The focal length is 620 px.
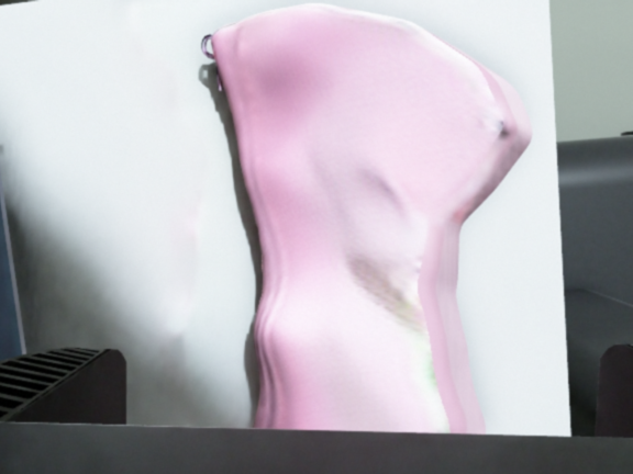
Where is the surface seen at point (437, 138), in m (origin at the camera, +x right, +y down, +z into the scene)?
(0.039, -0.031, 0.198)

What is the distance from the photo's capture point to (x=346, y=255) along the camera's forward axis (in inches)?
7.79

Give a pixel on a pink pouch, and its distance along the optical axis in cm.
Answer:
(370,351), 19.6 cm

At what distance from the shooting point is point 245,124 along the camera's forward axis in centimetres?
19.5

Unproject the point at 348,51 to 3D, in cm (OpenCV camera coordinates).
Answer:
(1.0, -5.6, 18.7)

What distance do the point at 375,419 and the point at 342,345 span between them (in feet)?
0.090

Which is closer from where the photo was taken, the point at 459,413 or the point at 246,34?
the point at 246,34

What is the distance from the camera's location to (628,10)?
84.9 centimetres

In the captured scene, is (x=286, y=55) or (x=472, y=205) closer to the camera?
(x=286, y=55)

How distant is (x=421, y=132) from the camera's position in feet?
0.644

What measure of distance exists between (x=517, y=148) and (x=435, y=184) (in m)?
0.033

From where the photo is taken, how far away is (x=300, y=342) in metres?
0.191

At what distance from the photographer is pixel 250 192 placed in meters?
0.197

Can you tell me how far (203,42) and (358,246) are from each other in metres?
0.082

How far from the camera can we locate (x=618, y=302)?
554 millimetres

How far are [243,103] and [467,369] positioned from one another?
0.117 metres

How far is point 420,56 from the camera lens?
0.191 meters

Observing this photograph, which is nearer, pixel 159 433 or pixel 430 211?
pixel 159 433
